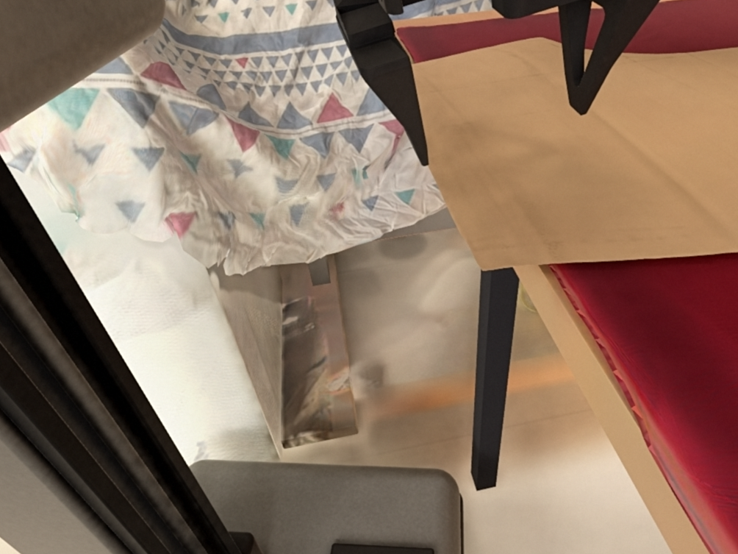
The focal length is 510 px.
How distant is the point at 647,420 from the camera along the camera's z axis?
15.8 centimetres

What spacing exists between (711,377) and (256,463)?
2.766ft

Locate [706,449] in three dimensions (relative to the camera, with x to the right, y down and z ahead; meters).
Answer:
(0.101, 0.051, 0.149)

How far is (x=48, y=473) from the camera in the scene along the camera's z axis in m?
0.382

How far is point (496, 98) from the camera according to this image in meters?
0.340

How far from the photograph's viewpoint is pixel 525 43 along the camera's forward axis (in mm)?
431

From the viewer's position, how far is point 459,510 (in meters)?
0.818

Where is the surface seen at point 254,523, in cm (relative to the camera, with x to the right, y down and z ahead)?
(-17.0, 37.2, 81.6)

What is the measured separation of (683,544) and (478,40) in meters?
0.431

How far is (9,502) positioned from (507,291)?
21.07 inches

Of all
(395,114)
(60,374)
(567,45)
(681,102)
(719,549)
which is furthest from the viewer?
(60,374)

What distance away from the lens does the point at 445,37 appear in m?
0.473

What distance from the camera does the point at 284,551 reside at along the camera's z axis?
2.560 ft

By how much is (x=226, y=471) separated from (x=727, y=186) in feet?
2.785

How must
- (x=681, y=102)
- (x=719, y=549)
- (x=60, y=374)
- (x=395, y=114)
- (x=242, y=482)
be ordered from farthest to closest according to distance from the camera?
(x=242, y=482)
(x=60, y=374)
(x=681, y=102)
(x=395, y=114)
(x=719, y=549)

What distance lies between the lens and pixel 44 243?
0.348 metres

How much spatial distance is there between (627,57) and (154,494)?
0.550 metres

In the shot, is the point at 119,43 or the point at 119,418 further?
the point at 119,418

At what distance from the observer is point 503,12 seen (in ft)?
0.642

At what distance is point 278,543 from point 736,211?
0.766 metres

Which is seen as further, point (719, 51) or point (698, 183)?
point (719, 51)

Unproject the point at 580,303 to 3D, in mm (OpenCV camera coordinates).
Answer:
(84, 10, 198)

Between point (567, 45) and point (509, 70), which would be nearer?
point (567, 45)
